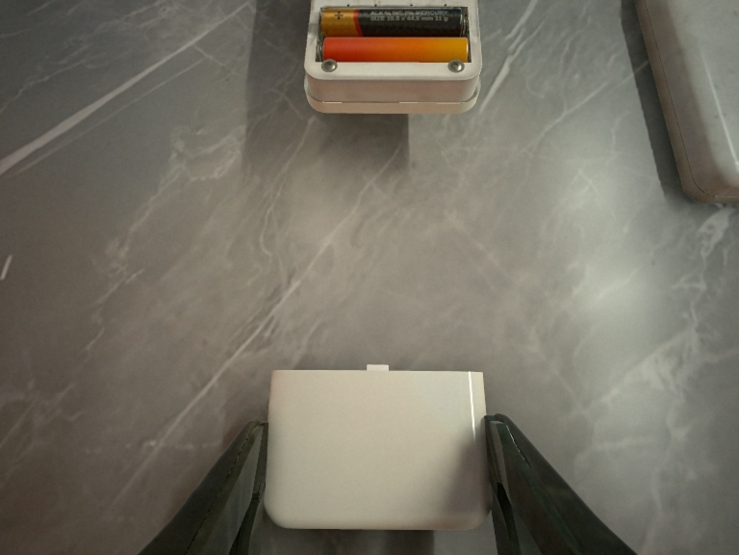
How far into the scene is the point at (52,450), counting from the camera? Answer in a sentence.
Answer: The depth of the point at (52,450) is 121 millimetres.
Tell me the distance between the camera and the red orange battery located at (375,47). Answer in a sentence.
Answer: The camera's distance to the red orange battery located at (375,47) comes out to 114 millimetres.
Quick one: depth of the point at (666,435)? Answer in a sentence.
Answer: Looking through the camera, the point at (666,435) is about 121 millimetres away.
